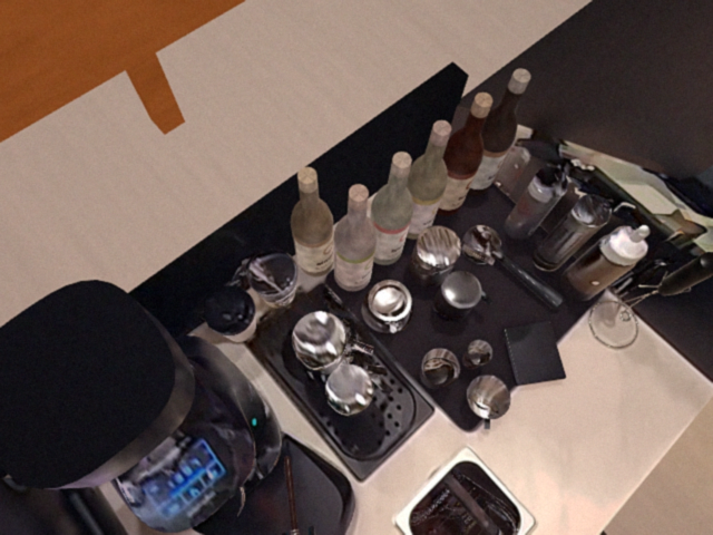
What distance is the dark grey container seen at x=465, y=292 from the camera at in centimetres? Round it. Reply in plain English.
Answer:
About 86 centimeters from the camera.
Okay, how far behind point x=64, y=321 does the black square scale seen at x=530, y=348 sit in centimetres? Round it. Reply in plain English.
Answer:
The black square scale seen at x=530, y=348 is 49 centimeters farther back.
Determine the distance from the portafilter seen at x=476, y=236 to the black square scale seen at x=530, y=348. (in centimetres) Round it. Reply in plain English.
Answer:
Approximately 22 centimeters.
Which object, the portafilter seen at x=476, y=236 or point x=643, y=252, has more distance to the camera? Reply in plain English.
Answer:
Farther: the portafilter seen at x=476, y=236
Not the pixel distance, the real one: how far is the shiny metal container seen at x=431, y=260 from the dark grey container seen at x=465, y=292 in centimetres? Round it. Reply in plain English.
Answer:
Just about 8 centimeters.
